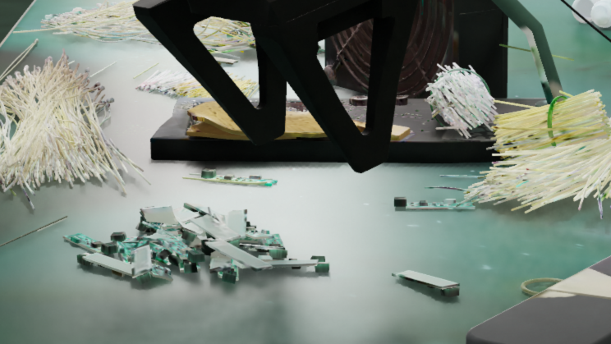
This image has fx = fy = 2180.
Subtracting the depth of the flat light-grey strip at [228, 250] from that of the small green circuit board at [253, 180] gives 143 mm.
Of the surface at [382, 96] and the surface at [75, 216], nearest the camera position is the surface at [382, 96].
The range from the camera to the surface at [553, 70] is 1122 mm.
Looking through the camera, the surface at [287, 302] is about 855 mm away.
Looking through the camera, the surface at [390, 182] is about 1039 mm away.
